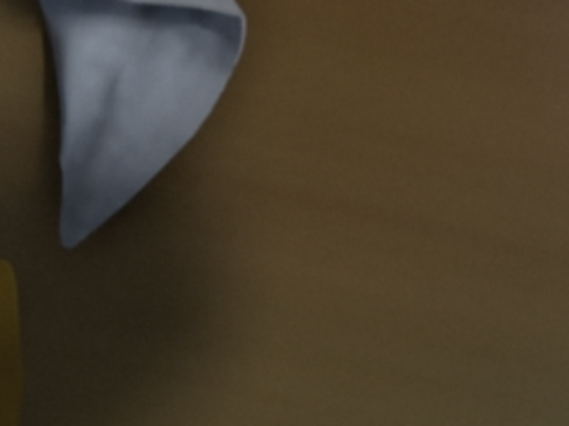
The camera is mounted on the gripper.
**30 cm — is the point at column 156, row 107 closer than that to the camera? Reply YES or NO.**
YES

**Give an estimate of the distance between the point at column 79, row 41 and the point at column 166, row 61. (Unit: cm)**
1.6 cm

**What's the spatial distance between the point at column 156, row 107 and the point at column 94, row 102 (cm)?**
1.2 cm

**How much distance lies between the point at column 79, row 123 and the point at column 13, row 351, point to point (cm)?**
9.8 cm

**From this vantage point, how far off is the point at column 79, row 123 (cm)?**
18.8 cm

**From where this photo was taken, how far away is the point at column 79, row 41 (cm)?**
18.5 cm

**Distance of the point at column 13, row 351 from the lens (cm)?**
9.5 cm

